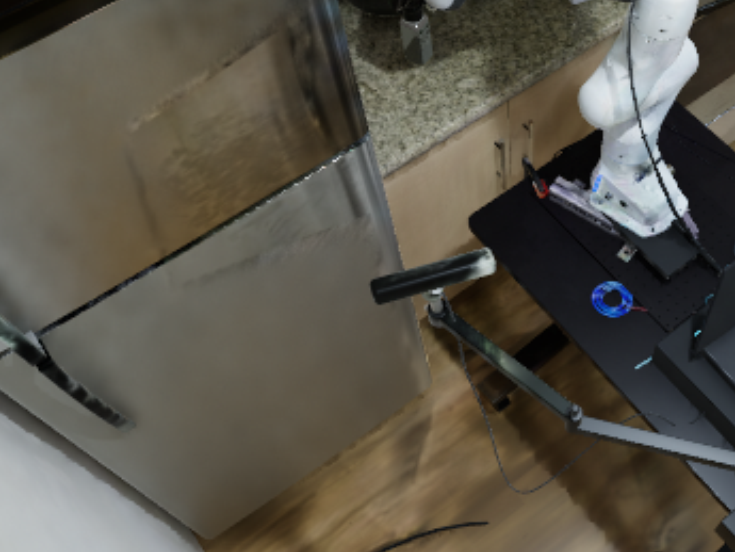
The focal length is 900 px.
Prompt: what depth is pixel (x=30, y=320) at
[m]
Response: 1.49

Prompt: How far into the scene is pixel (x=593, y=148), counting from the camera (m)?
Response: 2.04

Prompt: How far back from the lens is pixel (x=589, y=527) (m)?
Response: 2.42

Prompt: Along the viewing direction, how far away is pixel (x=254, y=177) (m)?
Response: 1.52

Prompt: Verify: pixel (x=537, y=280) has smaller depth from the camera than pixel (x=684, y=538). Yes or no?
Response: yes

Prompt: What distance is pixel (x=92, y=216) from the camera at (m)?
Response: 1.39

